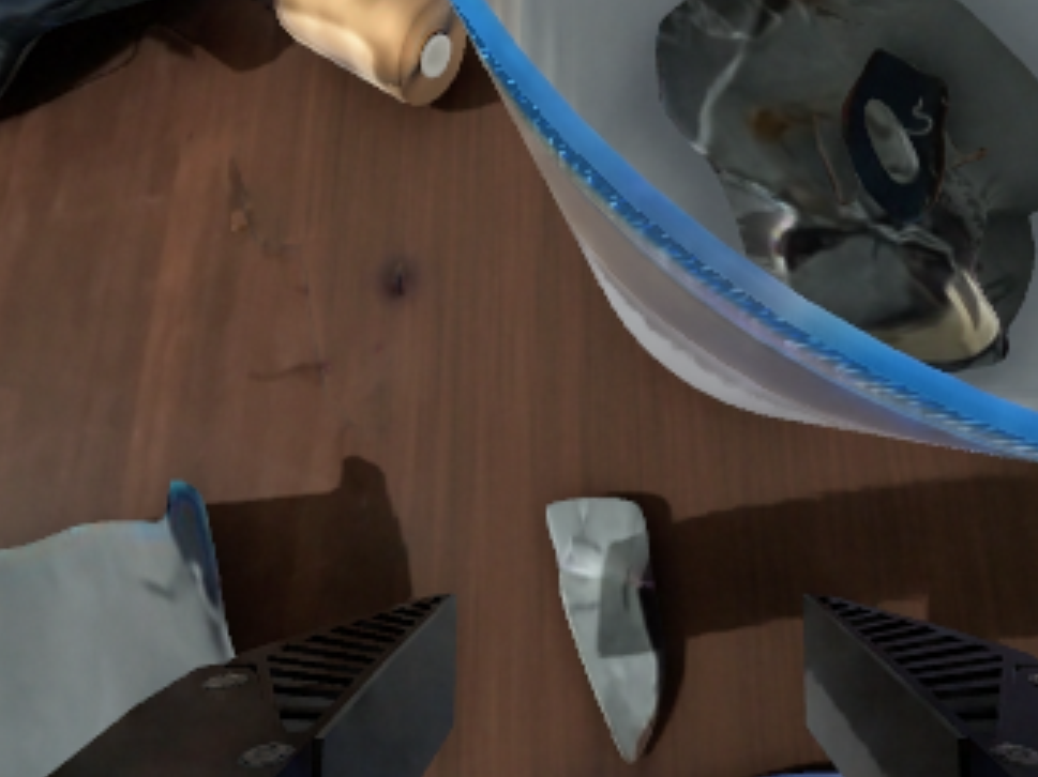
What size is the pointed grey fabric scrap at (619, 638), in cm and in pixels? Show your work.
Physical size ≈ 6.4 cm
Edges: (591, 498), (642, 753)
Size in pixels = √((642 − 591)² + (753 − 498)²) = 260 px
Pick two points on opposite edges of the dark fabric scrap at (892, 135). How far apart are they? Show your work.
Physical size ≈ 2.6 cm
Edges: (842, 132), (944, 140)
Size in pixels = √((944 − 842)² + (140 − 132)²) = 102 px
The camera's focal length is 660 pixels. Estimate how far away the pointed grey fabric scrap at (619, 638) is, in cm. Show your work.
Depth = focal length × physical size / size in pixels = 660 × 6.4 / 260 = 16.2 cm
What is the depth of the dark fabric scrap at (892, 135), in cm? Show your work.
Depth = focal length × physical size / size in pixels = 660 × 2.6 / 102 = 16.8 cm
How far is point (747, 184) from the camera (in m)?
0.180
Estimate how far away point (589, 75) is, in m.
0.176
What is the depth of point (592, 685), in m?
0.168
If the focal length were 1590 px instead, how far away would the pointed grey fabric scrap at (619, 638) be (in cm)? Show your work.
Depth = focal length × physical size / size in pixels = 1590 × 6.4 / 260 = 39.1 cm
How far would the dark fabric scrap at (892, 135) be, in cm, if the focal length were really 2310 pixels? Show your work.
Depth = focal length × physical size / size in pixels = 2310 × 2.6 / 102 = 58.9 cm
